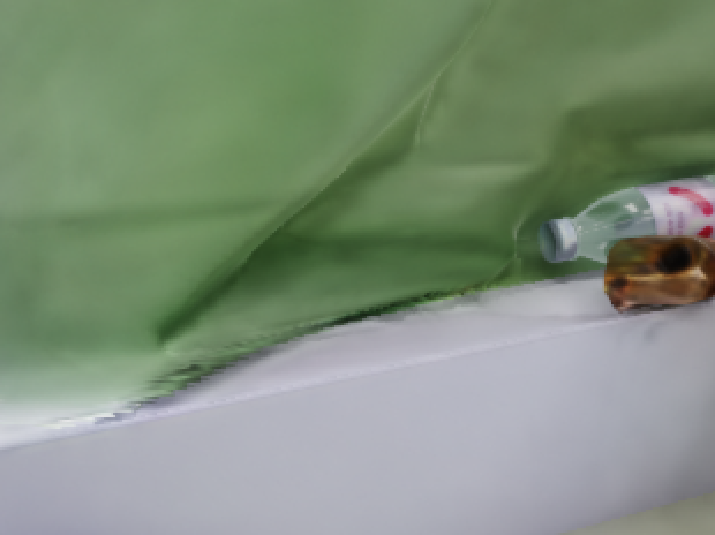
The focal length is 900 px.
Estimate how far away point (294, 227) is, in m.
0.607
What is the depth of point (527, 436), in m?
0.584
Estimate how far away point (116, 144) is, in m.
0.544
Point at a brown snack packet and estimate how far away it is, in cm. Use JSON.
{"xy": [697, 275], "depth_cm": 59.4}
